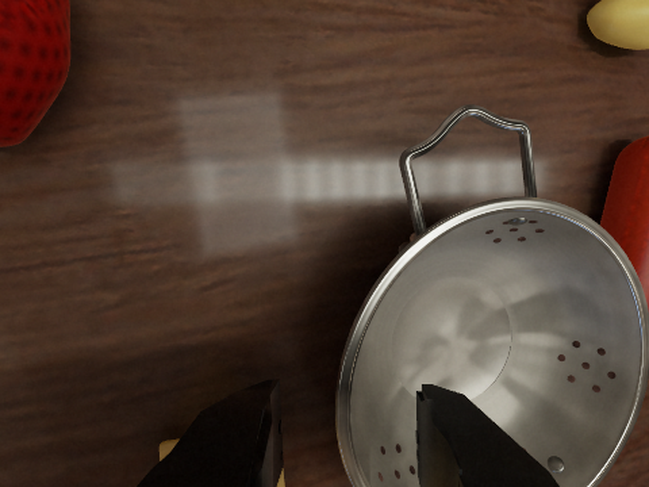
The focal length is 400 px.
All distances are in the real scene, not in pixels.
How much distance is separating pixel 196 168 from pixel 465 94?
0.294ft

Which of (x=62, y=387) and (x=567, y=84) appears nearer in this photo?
(x=62, y=387)

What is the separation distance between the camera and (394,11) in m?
0.12

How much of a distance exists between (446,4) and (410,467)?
0.15m

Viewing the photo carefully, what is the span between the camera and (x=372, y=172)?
12.6cm

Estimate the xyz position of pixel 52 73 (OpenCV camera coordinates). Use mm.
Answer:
(-56, -35, 85)

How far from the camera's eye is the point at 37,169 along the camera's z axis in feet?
0.34

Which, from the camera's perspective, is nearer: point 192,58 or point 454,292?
point 192,58

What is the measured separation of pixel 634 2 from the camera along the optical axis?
4.92 inches

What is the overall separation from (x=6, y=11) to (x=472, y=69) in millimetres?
121

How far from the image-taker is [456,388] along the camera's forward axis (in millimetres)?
138

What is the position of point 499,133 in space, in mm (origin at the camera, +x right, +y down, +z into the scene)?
(61, -38, 136)

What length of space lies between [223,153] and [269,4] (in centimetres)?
4.4

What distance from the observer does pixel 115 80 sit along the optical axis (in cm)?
10.7

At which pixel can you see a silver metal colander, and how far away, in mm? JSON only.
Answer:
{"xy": [509, 305], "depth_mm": 137}

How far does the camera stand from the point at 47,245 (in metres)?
0.11

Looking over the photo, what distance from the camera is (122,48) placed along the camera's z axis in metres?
0.11
